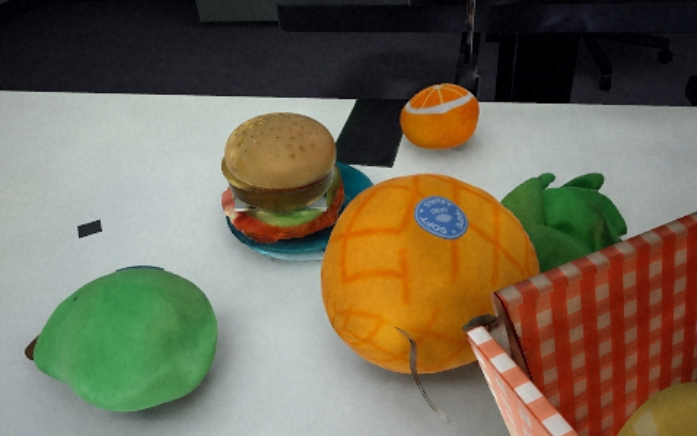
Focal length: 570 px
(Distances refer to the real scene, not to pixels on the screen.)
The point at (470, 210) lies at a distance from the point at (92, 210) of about 28.0 cm.
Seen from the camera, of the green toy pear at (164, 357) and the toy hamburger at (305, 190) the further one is the toy hamburger.
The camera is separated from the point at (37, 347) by 26.0 cm.
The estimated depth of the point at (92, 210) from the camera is 39.7 cm.
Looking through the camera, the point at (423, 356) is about 22.1 cm away.
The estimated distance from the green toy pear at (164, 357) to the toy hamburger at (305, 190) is 12.9 cm.
